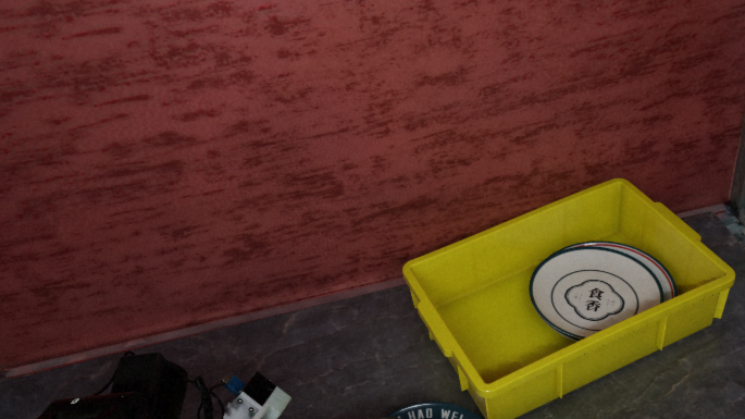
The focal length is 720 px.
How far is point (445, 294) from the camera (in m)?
1.036
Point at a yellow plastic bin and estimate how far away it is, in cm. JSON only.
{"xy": [450, 303], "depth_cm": 104.3}
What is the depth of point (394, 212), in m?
1.041
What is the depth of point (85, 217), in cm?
94.5
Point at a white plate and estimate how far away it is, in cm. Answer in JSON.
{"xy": [671, 286], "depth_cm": 98.6}
